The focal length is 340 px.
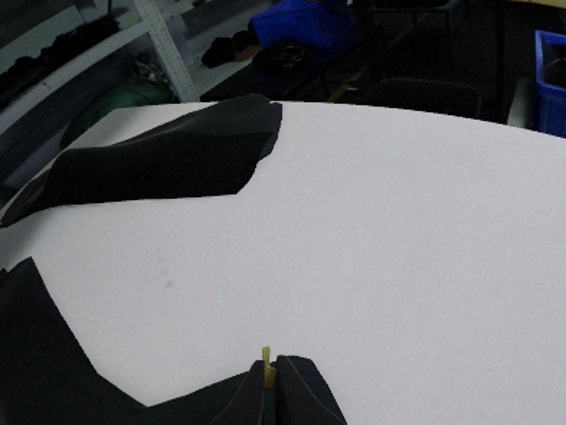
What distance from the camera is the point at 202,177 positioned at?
1.240ft

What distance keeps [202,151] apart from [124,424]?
1.052 ft

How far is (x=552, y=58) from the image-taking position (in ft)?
2.560

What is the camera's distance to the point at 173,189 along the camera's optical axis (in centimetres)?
38.2

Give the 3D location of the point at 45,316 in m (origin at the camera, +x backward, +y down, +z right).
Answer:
(-0.282, 0.103, -0.247)

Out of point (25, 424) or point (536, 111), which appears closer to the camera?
point (25, 424)

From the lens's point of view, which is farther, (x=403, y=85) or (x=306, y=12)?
(x=306, y=12)

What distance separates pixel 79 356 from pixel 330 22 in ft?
5.214

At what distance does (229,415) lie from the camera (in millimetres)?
64

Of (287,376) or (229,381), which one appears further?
(229,381)

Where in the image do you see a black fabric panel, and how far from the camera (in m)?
(128, 170), 0.404 m

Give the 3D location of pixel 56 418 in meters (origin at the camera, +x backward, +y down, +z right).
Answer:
(-0.161, 0.134, -0.151)

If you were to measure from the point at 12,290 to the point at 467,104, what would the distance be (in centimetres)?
115.3

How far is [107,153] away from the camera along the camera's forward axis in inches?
18.32

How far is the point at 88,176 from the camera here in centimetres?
44.0

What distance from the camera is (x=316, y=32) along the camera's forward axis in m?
1.347

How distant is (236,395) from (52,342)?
278 mm

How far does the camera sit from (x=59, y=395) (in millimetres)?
185
